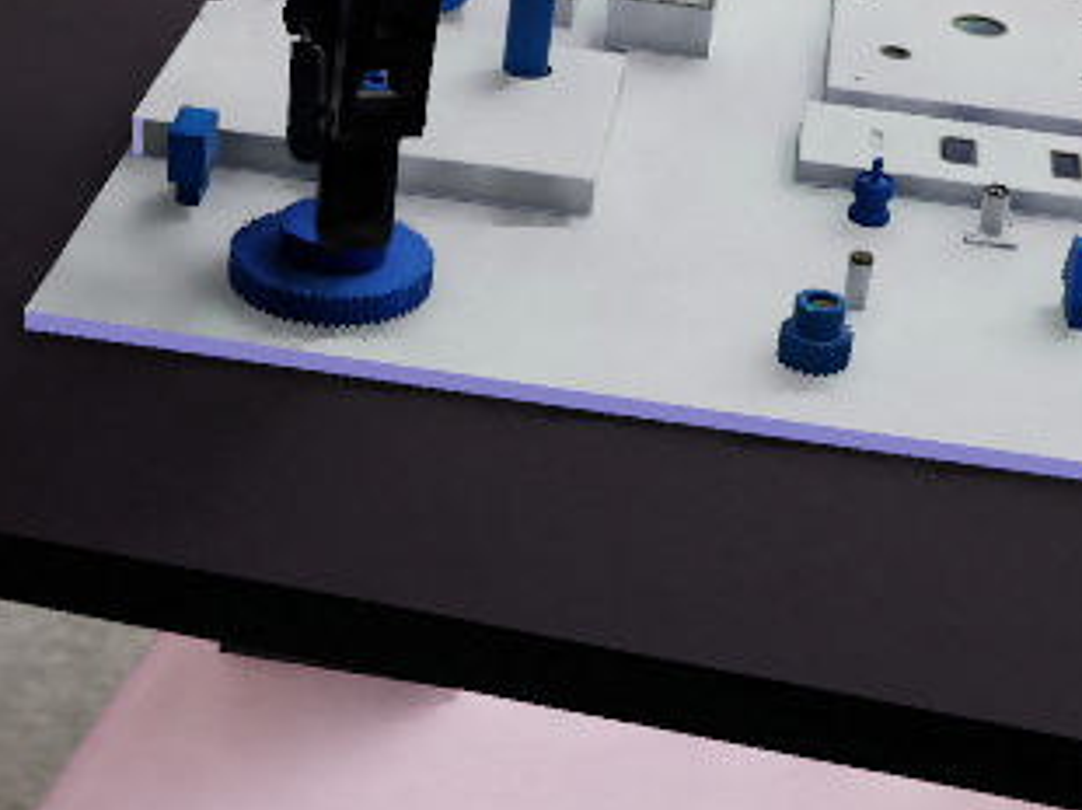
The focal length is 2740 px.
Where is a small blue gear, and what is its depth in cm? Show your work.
Location: (801, 343)
Edge pixels: (814, 289), (814, 377)
Size in pixels = 377 − 289 = 88 px
Physical size ≈ 2.6 cm
Depth = focal length × physical size / size in pixels = 2740 × 2.6 / 88 = 81.0 cm
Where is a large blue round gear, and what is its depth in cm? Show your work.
Location: (298, 267)
Edge pixels: (230, 244), (428, 291)
Size in pixels = √((428 − 230)² + (291 − 244)²) = 204 px
Physical size ≈ 6.2 cm
Depth = focal length × physical size / size in pixels = 2740 × 6.2 / 204 = 83.3 cm
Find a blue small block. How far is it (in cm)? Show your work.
Location: (190, 123)
Edge pixels: (193, 108), (193, 205)
Size in pixels = 205 − 108 = 97 px
Physical size ≈ 3.0 cm
Depth = focal length × physical size / size in pixels = 2740 × 3.0 / 97 = 84.7 cm
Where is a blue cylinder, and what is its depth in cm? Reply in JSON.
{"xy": [532, 61], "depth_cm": 94.0}
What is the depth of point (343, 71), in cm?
73.1
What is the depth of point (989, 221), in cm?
89.4
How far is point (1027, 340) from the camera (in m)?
0.839
